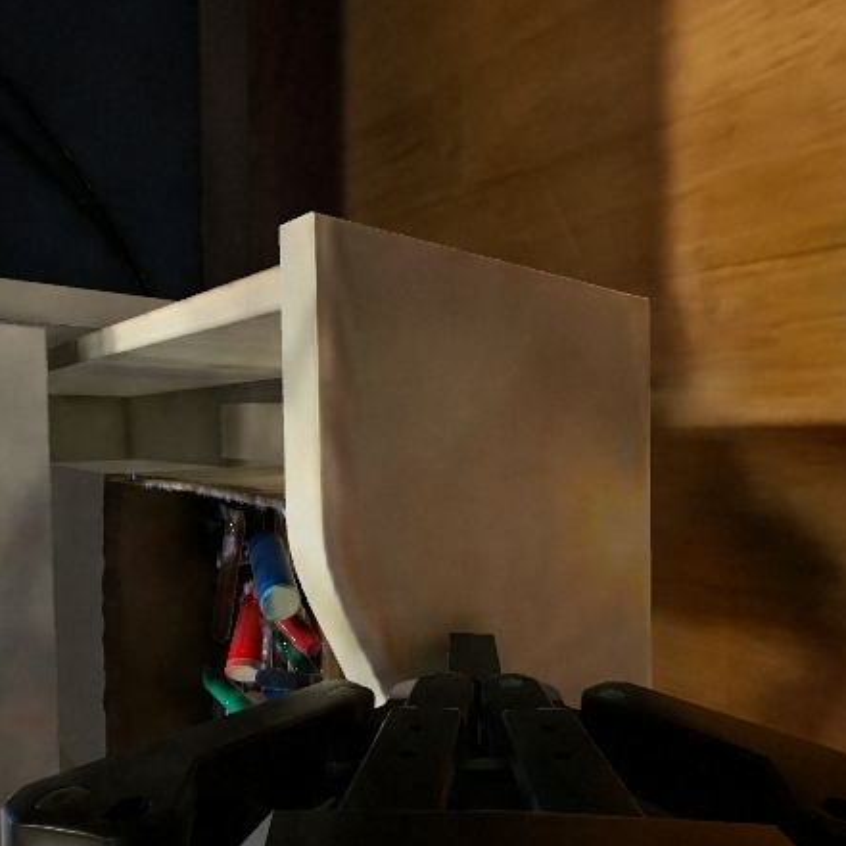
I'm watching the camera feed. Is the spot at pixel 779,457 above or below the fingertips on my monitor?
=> above
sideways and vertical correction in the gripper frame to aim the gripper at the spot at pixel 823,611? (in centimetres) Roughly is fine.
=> 28 right, then 7 down
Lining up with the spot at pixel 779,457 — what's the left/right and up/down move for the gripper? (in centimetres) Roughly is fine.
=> 26 right, then 5 up
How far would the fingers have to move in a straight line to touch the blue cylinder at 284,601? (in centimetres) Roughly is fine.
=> 12
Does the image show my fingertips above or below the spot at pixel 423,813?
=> above
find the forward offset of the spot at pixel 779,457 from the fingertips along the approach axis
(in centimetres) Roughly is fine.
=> 36
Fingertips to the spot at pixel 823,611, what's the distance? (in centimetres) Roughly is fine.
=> 44
